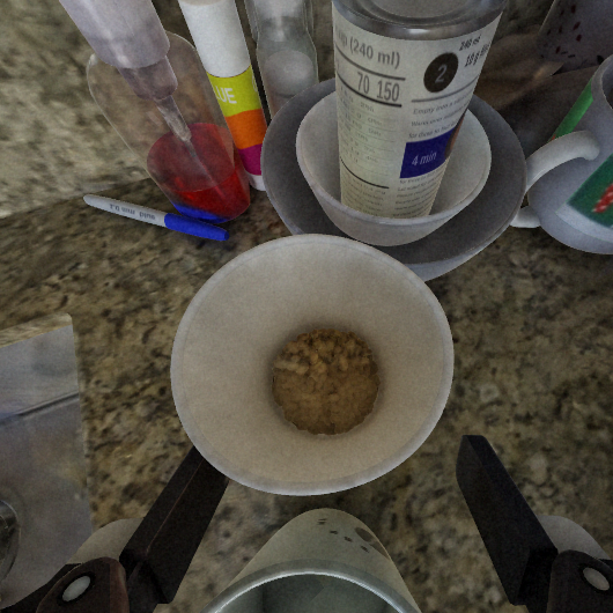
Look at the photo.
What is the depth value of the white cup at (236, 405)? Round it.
4 in.

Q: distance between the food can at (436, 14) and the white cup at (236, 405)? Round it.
7 in.

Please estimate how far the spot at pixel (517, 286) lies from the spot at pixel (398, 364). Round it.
6 in.

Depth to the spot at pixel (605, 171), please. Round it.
5 in.

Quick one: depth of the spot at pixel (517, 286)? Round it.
7 in.

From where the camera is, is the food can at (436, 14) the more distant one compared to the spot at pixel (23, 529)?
No.

